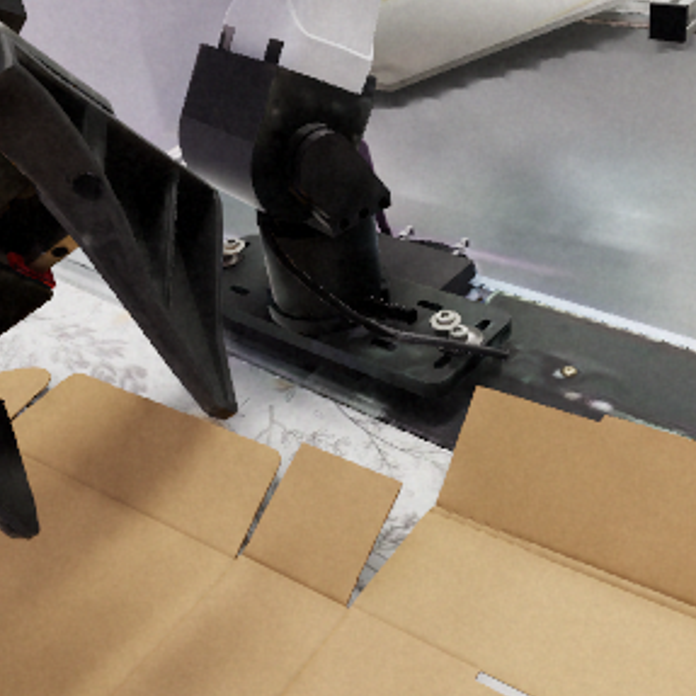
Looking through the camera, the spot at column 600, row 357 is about 50cm away.
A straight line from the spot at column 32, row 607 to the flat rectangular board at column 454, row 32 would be 63cm long.
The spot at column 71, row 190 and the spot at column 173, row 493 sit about 23cm from each other.
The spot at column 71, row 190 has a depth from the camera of 27cm.
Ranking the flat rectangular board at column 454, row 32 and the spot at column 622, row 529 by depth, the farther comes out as the flat rectangular board at column 454, row 32.
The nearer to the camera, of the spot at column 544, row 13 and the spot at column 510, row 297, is the spot at column 510, row 297.
